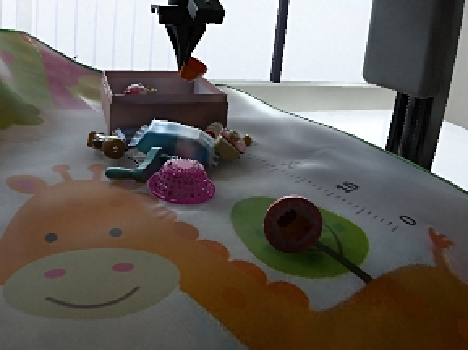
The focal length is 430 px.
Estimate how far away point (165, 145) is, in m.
0.566
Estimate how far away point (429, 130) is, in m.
0.931
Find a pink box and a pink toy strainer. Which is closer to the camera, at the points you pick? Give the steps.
Pink box: pixel (193, 91), depth ≈ 89.7 cm
Pink toy strainer: pixel (169, 167), depth ≈ 49.2 cm
Compare the depths: 49.2 < 89.7
Closer to the camera: pink toy strainer
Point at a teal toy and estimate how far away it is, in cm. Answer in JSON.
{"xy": [151, 161], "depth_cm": 51.6}
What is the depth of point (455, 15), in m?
0.865
